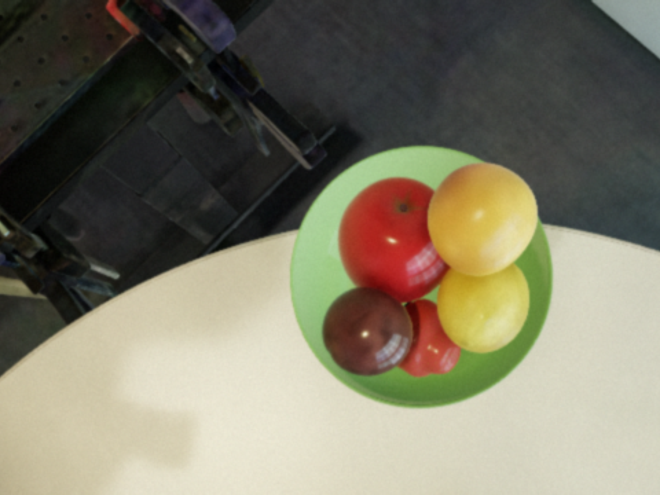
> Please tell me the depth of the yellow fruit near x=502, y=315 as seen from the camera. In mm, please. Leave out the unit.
495
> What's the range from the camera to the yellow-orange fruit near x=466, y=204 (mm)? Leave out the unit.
465
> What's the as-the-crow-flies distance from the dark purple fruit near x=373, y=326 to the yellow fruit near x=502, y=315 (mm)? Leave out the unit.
74
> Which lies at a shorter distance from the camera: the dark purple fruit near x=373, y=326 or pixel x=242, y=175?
dark purple fruit near x=373, y=326
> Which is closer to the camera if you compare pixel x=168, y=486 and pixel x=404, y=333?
pixel x=404, y=333
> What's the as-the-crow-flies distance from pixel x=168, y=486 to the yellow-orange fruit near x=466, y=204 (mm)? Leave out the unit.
286
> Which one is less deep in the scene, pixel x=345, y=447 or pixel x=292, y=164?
pixel x=345, y=447
